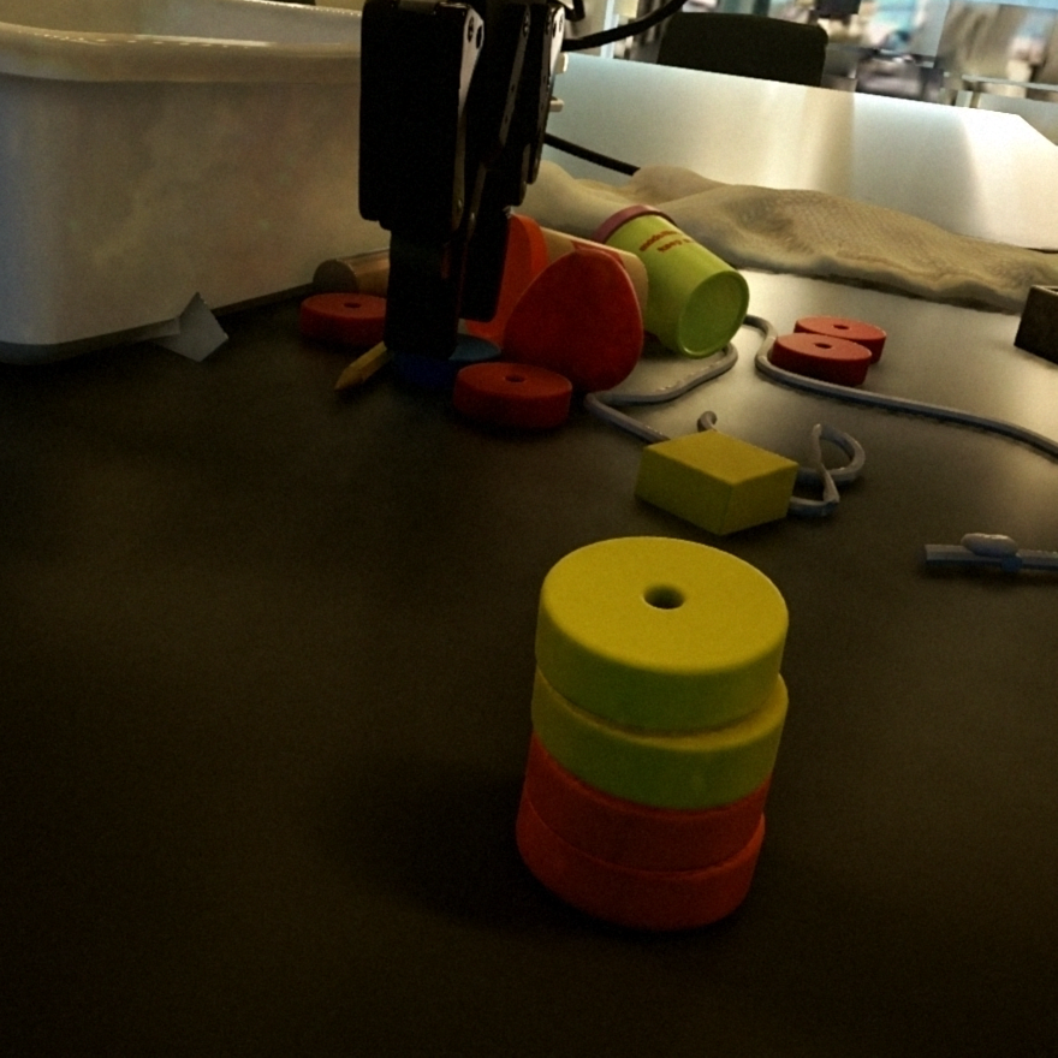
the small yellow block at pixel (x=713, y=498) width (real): 0.041 m.
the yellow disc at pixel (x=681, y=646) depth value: 0.162 m.
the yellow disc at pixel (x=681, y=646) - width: 0.033 m.
